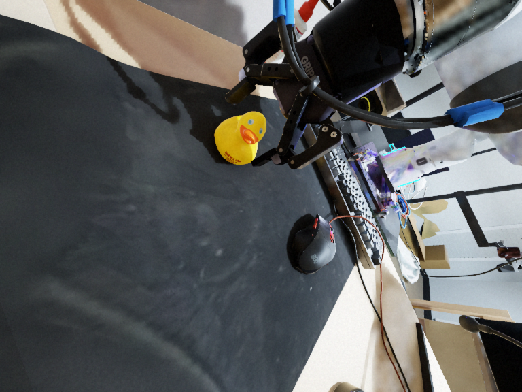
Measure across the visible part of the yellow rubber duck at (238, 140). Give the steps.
True size ≈ 6.3 cm
Edge pixels: (216, 147), (265, 132)
Size in pixels = √((265 − 216)² + (147 − 132)²) = 51 px
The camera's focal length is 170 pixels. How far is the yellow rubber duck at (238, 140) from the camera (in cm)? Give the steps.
Depth = focal length × true size / size in pixels = 170 × 6.3 / 51 = 21.0 cm
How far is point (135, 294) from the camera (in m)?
0.116
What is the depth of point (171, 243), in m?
0.145
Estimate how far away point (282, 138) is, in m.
0.183
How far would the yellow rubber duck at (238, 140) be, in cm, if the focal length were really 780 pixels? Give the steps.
Depth = focal length × true size / size in pixels = 780 × 6.3 / 51 = 96.4 cm
